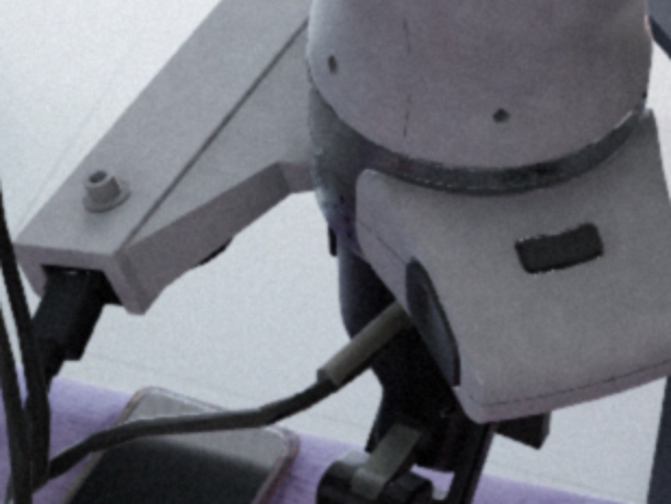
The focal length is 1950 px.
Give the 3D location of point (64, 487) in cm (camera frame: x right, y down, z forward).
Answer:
(-11.4, 9.9, 83.4)

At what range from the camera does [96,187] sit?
52.2 centimetres

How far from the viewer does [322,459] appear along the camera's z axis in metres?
0.851

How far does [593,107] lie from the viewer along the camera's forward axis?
1.537ft

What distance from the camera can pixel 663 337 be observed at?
46.7 cm

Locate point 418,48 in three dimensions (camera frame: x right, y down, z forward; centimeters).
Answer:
(1.9, -4.7, 45.1)

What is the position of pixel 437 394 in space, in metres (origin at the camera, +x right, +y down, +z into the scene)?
(0.028, 0.040, 0.545)

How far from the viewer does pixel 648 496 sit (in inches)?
52.45

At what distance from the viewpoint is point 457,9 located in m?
0.435

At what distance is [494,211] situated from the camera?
18.78 inches

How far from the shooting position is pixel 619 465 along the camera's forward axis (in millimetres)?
1385

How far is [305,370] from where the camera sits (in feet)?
4.770
